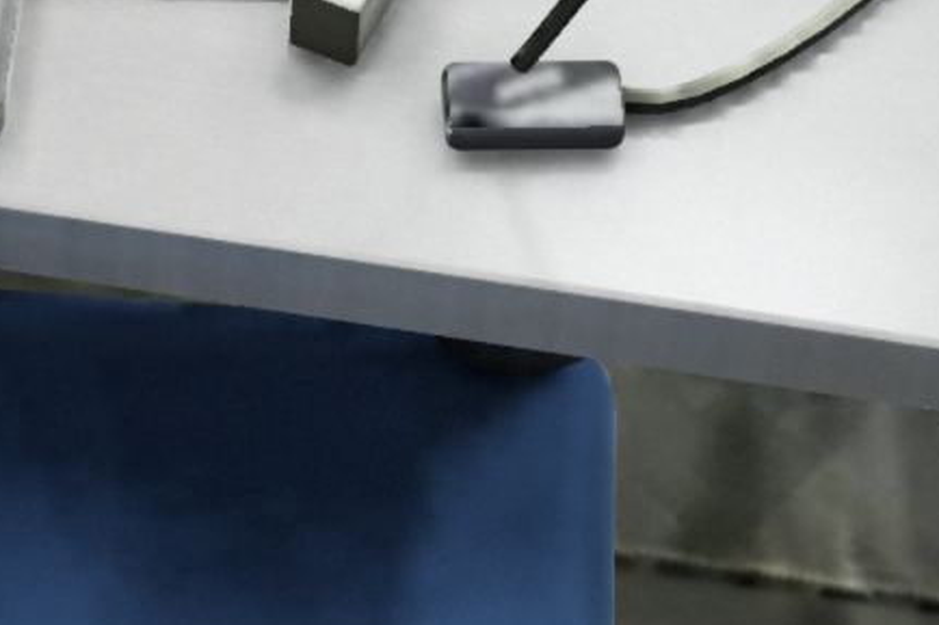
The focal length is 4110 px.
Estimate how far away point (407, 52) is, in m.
1.077
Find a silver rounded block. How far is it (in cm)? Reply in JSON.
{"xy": [481, 107], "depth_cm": 105.2}
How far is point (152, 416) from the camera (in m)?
1.351
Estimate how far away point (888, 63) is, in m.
1.085
